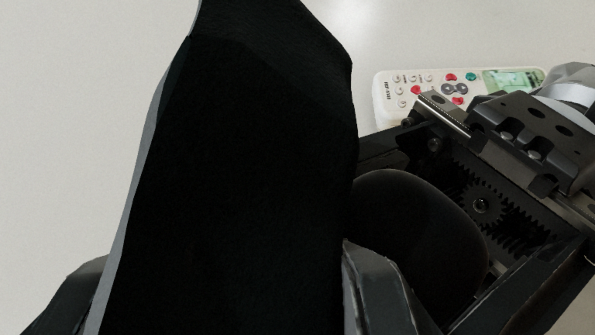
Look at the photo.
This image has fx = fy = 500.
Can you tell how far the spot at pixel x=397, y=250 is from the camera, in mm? Close to 114 mm.
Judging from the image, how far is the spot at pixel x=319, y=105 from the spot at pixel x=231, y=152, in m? ~0.025 m
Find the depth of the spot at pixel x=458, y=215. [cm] Estimated at 12.4 cm.
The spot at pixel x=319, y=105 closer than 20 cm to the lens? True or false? true
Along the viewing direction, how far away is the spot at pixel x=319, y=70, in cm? 10.1 cm or so.
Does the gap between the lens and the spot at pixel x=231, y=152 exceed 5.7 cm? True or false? true
